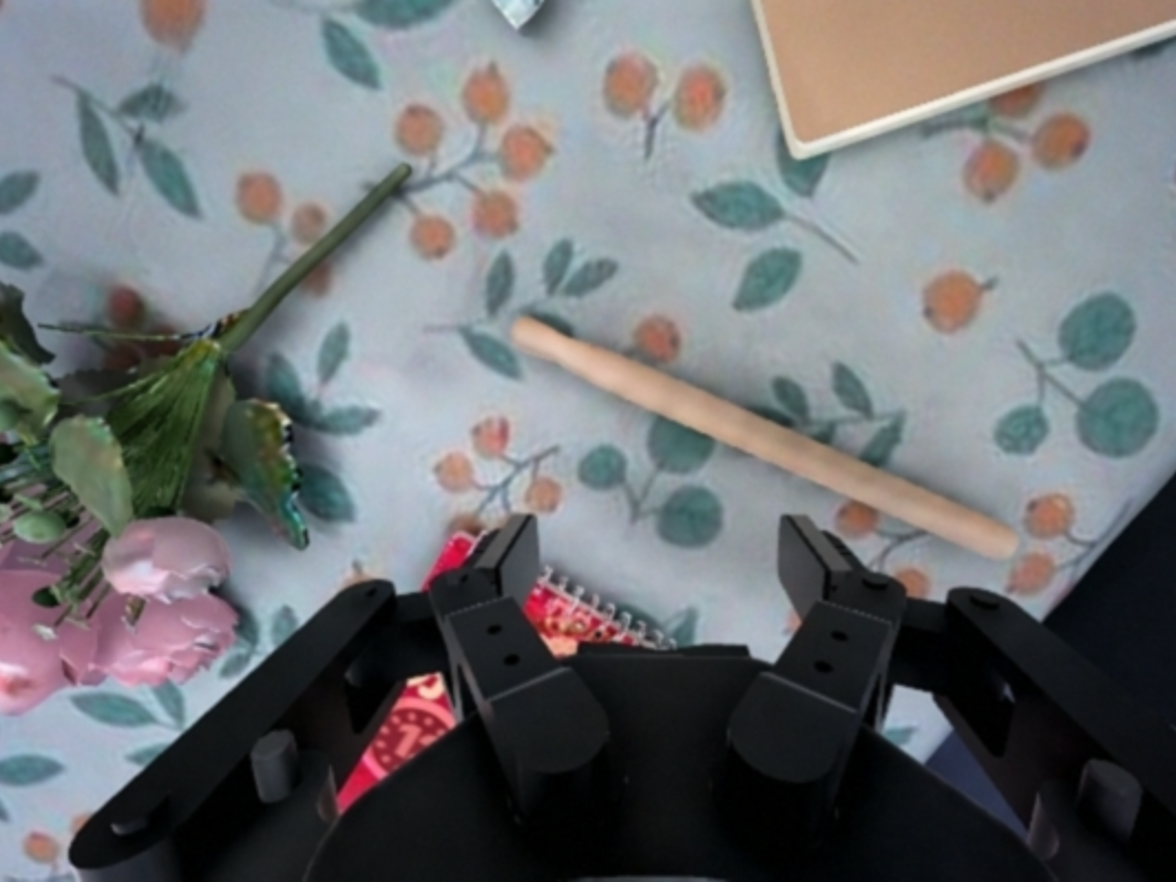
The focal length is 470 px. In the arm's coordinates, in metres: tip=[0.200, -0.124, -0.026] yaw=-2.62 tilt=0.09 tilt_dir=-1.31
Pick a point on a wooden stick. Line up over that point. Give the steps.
Wooden stick: at (796, 452)
Spot straight below the gripper: (650, 486)
Offset right in the picture: about 0.061 m
Offset up in the picture: about 0.019 m
Picture right, in the arm's axes = (cos(yaw), sin(yaw)) = (cos(-2.62), sin(-2.62)) = (-0.867, -0.498)
Picture up, in the arm's axes = (-sin(yaw), cos(yaw)) = (0.498, -0.867)
Move = offset right * picture right + offset up * picture up = 0.061 * (-0.867, -0.498) + 0.019 * (0.498, -0.867) = (-0.043, -0.047) m
New position = tip + move = (0.200, -0.124) + (-0.043, -0.047) = (0.157, -0.171) m
Distance to move = sqrt((-0.043)^2 + (-0.047)^2) = 0.064 m
Lined up to begin with (within 0.02 m)? 0.064 >= 0.02, so no
